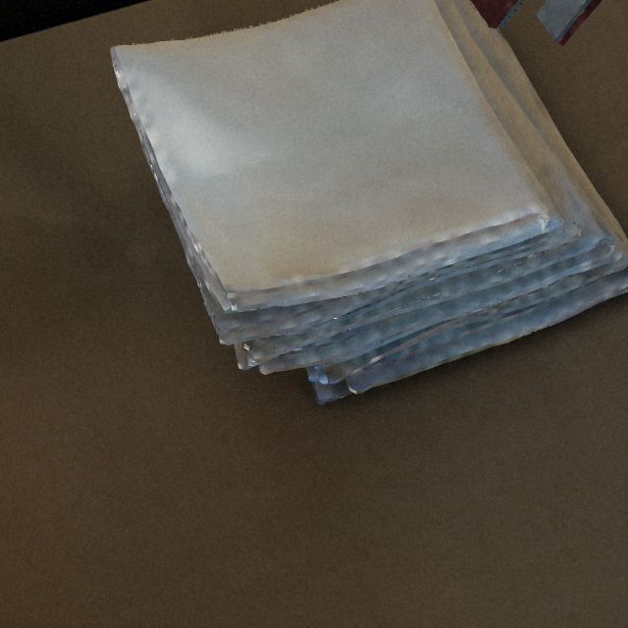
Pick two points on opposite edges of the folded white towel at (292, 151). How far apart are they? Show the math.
True span ≈ 15.5 cm
Endpoints: (160, 194), (480, 91)
Span in the image = sqrt((480 - 160)^2 + (194 - 91)^2) = 336 px
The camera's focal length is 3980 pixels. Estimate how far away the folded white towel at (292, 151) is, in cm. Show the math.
Depth = focal length * true span / span in the image = 3980 * 15.5 / 336 = 183.6 cm
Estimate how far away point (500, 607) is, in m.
1.718
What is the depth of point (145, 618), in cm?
172.2
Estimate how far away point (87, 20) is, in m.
1.944
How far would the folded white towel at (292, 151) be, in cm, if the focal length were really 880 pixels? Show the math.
Depth = focal length * true span / span in the image = 880 * 15.5 / 336 = 40.6 cm
